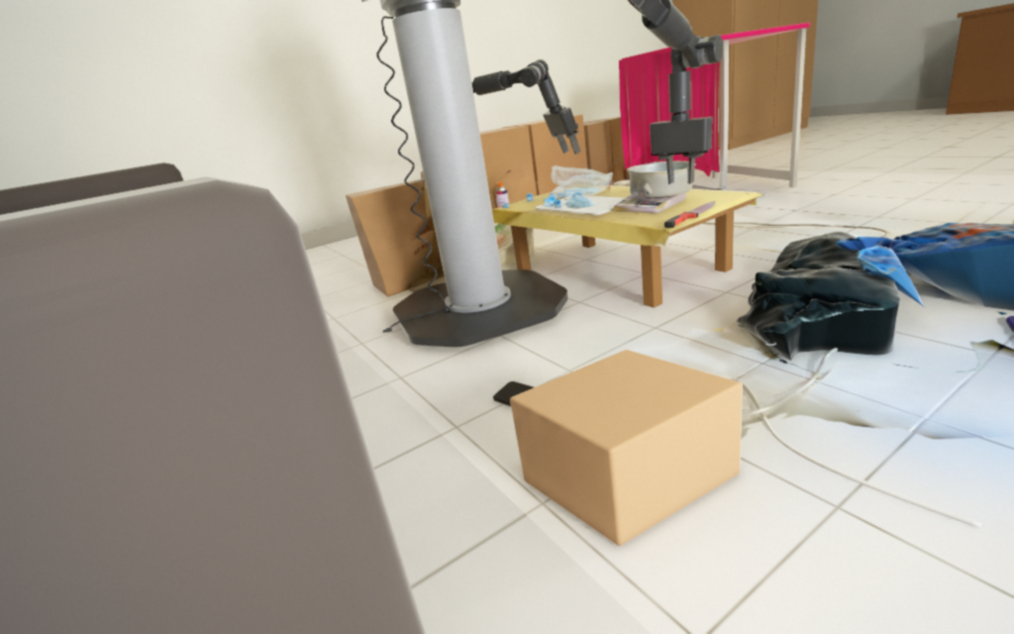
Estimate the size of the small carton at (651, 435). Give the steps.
Real size ≈ 35.5 cm
Edges: (531, 485), (741, 398)
Size in pixels = √((741 - 531)² + (485 - 398)²) = 227 px
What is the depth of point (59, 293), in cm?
27.4
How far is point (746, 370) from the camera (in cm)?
109.7
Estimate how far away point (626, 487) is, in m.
0.697
